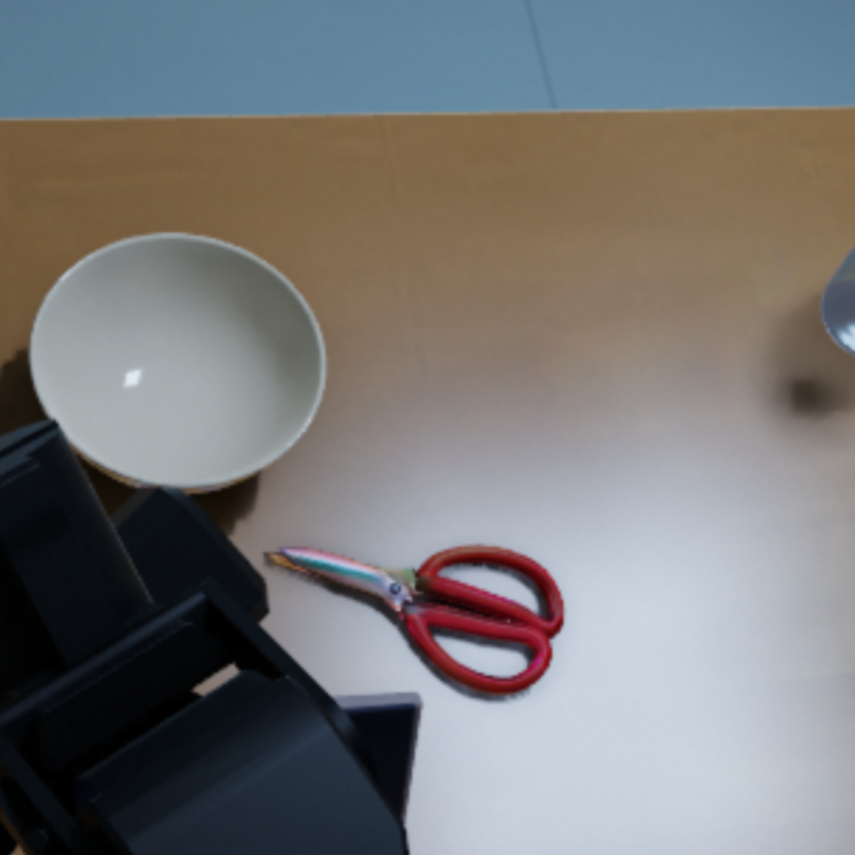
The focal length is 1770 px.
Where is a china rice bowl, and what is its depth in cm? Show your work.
Position in the image: (155, 320)
Opposite edges: (78, 262), (276, 459)
Span in the image = √((276 - 78)² + (459 - 262)²) = 279 px
True span ≈ 14.1 cm
Distance from the camera = focal length × true span / span in the image = 1770 × 14.1 / 279 = 89.5 cm
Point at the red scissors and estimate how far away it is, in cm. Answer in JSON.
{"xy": [525, 629], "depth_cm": 88.6}
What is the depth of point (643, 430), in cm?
96.7
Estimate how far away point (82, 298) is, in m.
0.891
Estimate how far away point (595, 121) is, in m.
1.061
